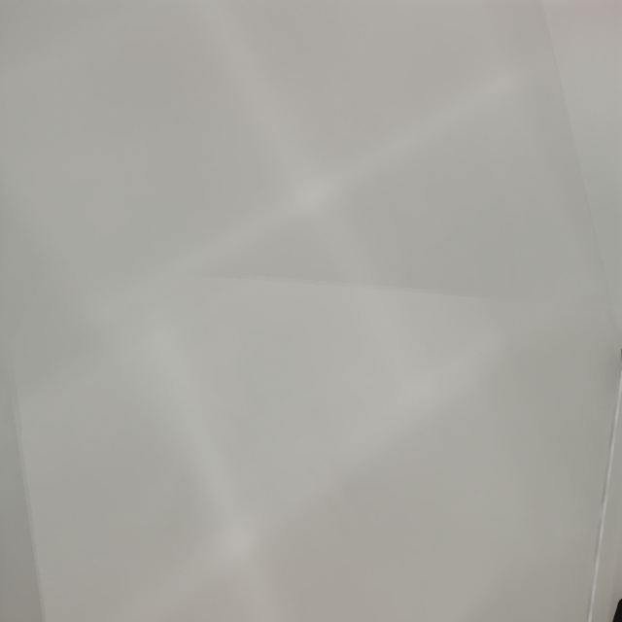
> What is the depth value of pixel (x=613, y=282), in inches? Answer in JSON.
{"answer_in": 4.0}
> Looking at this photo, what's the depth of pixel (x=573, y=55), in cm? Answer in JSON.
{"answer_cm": 9.9}
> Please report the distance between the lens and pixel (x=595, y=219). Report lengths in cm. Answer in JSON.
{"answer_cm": 10.1}
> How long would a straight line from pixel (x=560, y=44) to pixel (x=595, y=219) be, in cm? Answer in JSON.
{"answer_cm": 2.4}
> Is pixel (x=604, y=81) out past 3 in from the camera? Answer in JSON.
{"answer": true}
